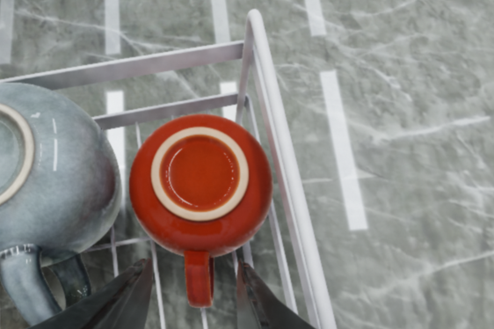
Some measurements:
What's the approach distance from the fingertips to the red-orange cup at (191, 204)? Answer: 3.6 centimeters
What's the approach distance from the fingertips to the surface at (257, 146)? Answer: 6.9 centimeters
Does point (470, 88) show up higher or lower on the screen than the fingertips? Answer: Higher
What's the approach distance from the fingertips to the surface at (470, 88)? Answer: 19.9 centimeters
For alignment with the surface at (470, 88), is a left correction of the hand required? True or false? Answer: False
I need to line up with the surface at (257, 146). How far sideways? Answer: 3.1 centimeters to the right
